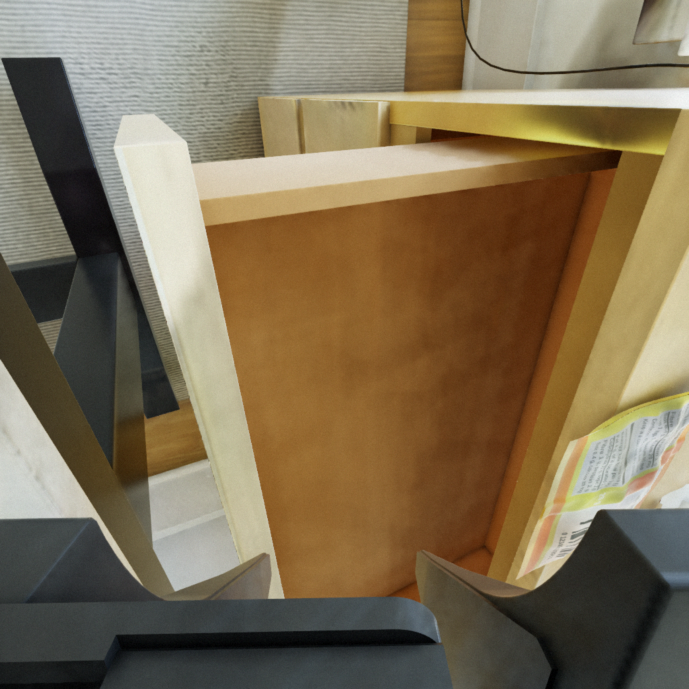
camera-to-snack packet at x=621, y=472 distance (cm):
21.6
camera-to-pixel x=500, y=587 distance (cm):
9.2
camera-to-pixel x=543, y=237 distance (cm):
43.8
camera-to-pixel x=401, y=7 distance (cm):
75.1
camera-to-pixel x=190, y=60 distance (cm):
66.0
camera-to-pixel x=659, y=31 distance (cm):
53.0
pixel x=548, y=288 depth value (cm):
48.4
